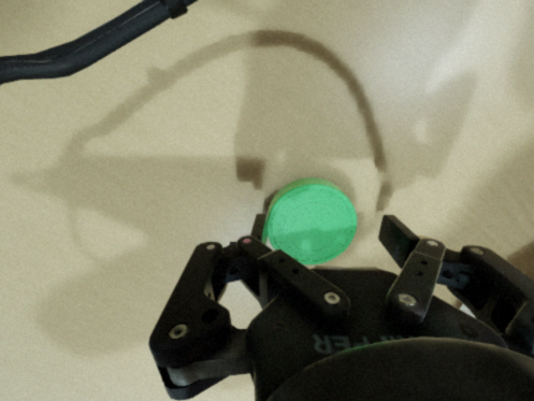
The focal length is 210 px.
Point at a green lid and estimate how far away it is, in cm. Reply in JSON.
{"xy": [303, 219], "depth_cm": 15.6}
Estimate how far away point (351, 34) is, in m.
0.13
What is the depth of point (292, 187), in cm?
15.0
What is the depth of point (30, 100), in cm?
14.1
